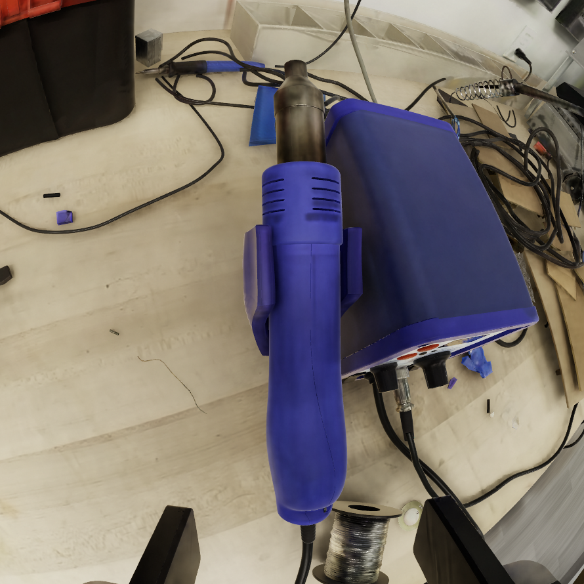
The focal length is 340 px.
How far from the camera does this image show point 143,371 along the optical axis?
0.219m

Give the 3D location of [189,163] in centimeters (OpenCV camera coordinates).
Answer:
(-9.8, -12.5, 29.9)

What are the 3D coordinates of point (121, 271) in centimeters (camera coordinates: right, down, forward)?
(-13.5, -1.7, 24.2)

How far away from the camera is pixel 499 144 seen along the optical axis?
1.510 ft

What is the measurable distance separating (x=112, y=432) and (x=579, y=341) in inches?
19.87

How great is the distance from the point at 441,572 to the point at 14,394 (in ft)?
0.903

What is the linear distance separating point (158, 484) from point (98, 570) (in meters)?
0.089

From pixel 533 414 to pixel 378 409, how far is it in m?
0.231

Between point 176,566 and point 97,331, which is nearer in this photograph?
point 176,566

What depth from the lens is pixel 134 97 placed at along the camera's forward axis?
29.9 centimetres

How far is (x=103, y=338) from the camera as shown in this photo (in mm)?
219

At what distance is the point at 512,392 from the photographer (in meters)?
0.299

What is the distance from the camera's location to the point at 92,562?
0.495 feet

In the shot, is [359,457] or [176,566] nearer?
[176,566]

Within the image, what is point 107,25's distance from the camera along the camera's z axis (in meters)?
0.191

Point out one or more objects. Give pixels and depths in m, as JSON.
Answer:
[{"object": "crumpled blue plastic scrap", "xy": [483, 363], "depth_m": 0.291}, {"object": "solder wire spool", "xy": [345, 563], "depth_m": 0.163}, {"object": "soldering iron holder", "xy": [504, 87], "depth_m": 0.366}, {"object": "black wire", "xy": [167, 194], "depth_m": 0.264}]

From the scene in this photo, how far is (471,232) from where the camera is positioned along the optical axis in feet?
0.516

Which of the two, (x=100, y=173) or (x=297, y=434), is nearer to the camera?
(x=297, y=434)
